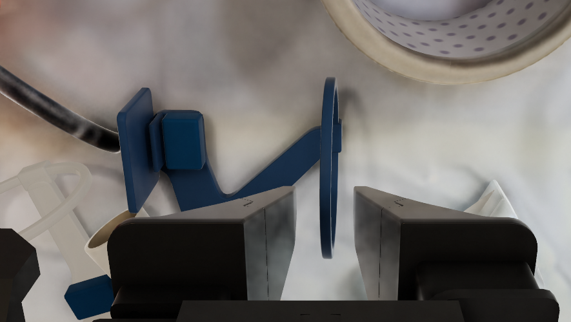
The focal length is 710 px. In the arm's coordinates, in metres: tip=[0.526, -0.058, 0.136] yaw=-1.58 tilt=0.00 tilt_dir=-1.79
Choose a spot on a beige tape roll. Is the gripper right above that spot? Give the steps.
Beige tape roll: pixel (488, 48)
Going straight down, the gripper lands at: (325, 136)
Error right in the picture ≈ 0.051 m
Error up in the picture ≈ 0.042 m
Picture right, in the arm's axes = (cos(yaw), sin(yaw)) = (cos(-1.58), sin(-1.58)) = (-0.009, -1.000)
Picture up, in the arm's axes = (-sin(yaw), cos(yaw)) = (1.000, -0.009)
Move = error right × picture right + error up × picture up = 0.051 × (-0.009, -1.000) + 0.042 × (1.000, -0.009) = (0.042, -0.051) m
New position = tip + move = (0.526, -0.058) + (0.042, -0.051) = (0.568, -0.109) m
Length of the move = √(0.042² + (-0.051)²) = 0.066 m
Lined up (within 0.02 m)? 0.066 ≥ 0.02, so no
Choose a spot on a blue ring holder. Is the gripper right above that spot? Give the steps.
Blue ring holder: pixel (163, 141)
Going straight down, the gripper lands at: (325, 136)
Error right in the picture ≈ -0.062 m
Error up in the picture ≈ -0.003 m
Picture right, in the arm's axes = (cos(yaw), sin(yaw)) = (cos(-1.58), sin(-1.58)) = (-0.009, -1.000)
Picture up, in the arm's axes = (-sin(yaw), cos(yaw)) = (1.000, -0.009)
Move = error right × picture right + error up × picture up = -0.062 × (-0.009, -1.000) + (-0.003) × (1.000, -0.009) = (-0.002, 0.062) m
New position = tip + move = (0.526, -0.058) + (-0.002, 0.062) = (0.524, 0.004) m
Length of the move = √((-0.002)² + 0.062²) = 0.062 m
Lined up (within 0.02 m)? 0.062 ≥ 0.02, so no
